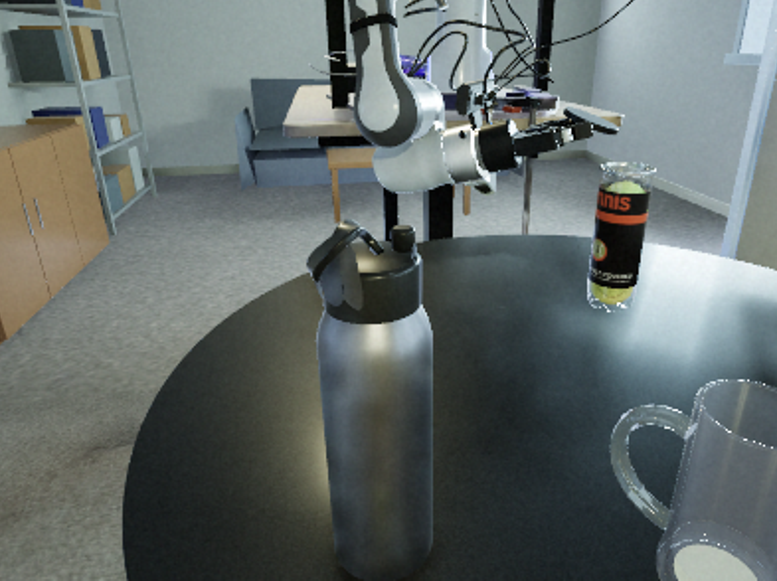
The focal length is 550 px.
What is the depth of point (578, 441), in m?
0.56
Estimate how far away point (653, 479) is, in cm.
51.5
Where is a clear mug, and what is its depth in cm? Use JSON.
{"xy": [744, 526], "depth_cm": 35.0}
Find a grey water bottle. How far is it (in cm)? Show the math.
Location: (392, 441)
Edges: (324, 443), (432, 443)
Apparent size = 432 - 324 = 108 px
True size ~ 7.6 cm
Distance = focal length * true size / apparent size = 550 * 7.6 / 108 = 38.7 cm
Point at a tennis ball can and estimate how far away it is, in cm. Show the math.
Location: (621, 190)
Edges: (612, 312), (628, 162)
Apparent size = sqrt((628 - 612)**2 + (312 - 162)**2) = 151 px
True size ~ 22.5 cm
Distance = focal length * true size / apparent size = 550 * 22.5 / 151 = 82.0 cm
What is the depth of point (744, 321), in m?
0.81
